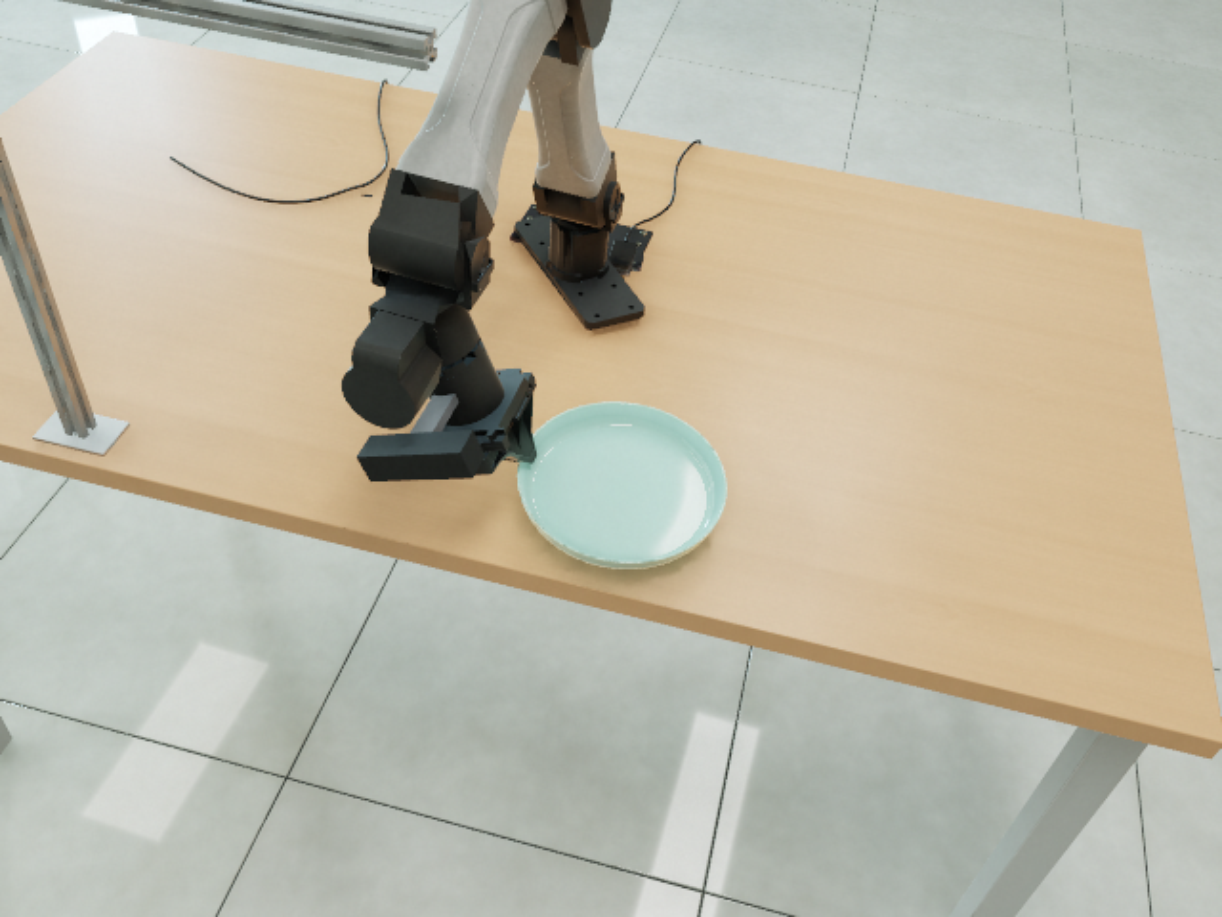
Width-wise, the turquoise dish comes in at 0.183 m.
